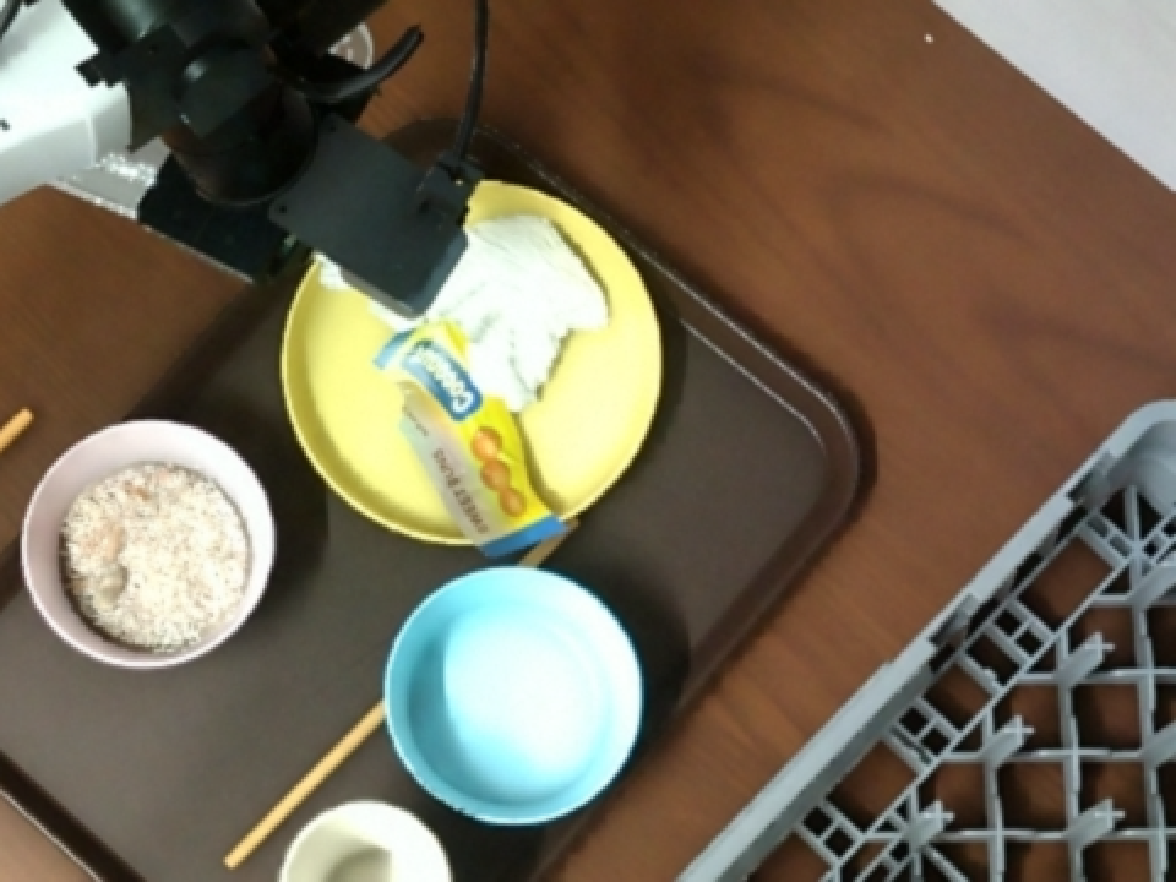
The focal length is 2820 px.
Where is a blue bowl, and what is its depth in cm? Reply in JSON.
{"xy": [554, 709], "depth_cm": 135.4}
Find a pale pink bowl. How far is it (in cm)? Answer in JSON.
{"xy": [40, 518], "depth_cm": 135.3}
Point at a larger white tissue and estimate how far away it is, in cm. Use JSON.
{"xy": [501, 268], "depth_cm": 139.7}
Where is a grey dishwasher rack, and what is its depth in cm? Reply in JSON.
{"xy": [893, 687], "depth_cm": 125.6}
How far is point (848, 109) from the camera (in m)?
1.433
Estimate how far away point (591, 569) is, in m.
1.374
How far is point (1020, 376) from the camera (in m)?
1.394
